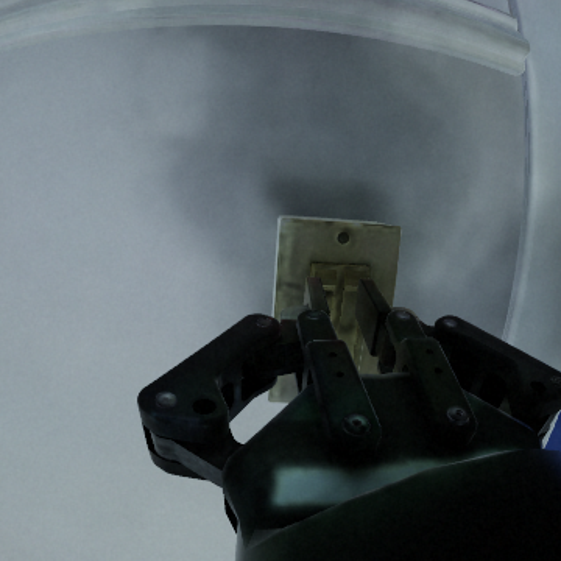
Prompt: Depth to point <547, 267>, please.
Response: 24 cm, roughly.

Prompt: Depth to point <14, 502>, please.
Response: 30 cm, roughly.

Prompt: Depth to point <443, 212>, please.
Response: 23 cm, roughly.

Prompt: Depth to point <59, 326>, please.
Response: 24 cm, roughly.

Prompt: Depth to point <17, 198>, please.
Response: 21 cm, roughly.

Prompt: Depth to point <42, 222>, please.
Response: 22 cm, roughly.

